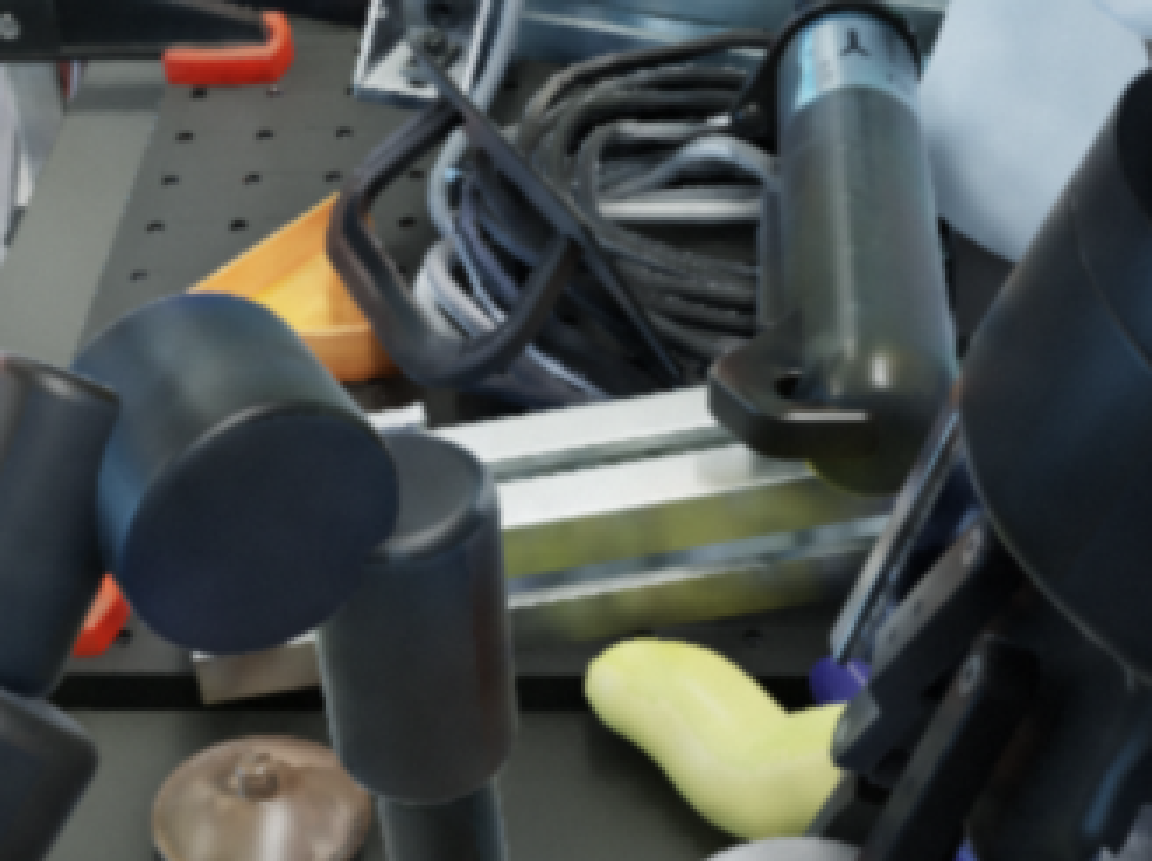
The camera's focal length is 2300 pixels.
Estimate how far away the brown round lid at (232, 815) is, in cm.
52.0
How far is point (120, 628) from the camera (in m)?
0.561
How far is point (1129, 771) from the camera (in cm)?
26.6
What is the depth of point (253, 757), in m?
0.513
